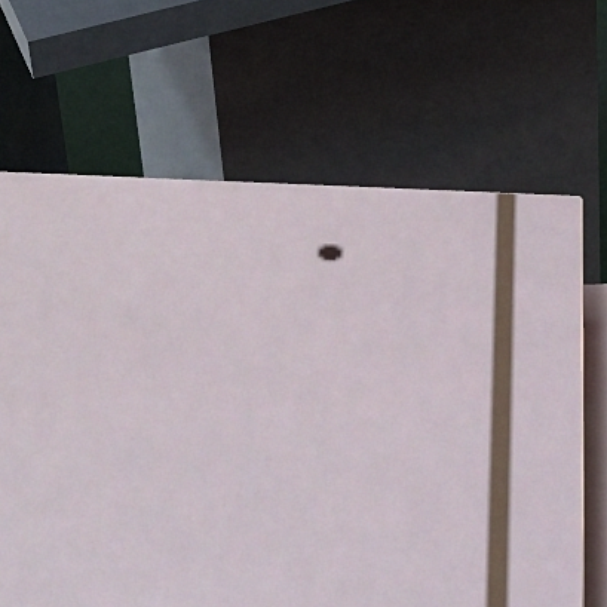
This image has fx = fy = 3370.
Please tell me the depth of point [572, 420] as seen from the camera. No need to be exact. Point [572, 420] sits 78 cm from the camera.
Point [316, 192] — depth? No need to be exact. From the viewpoint of this photo, point [316, 192] is 84 cm away.
Is point [474, 184] nearer to the camera than point [110, 165], or the other way round? Weighing point [110, 165] against point [474, 184] for camera distance, the nearer is point [474, 184].
Quick one: depth of point [276, 89]? No need to be exact. The camera's distance to point [276, 89] comes out to 98 cm.
I want to know how far point [186, 434] is from the camera. No need to be exact. The camera sees point [186, 434] at a depth of 78 cm.
How far is point [110, 165] located from point [474, 184]? No need to be exact. The distance of point [110, 165] from point [474, 184] is about 138 cm.
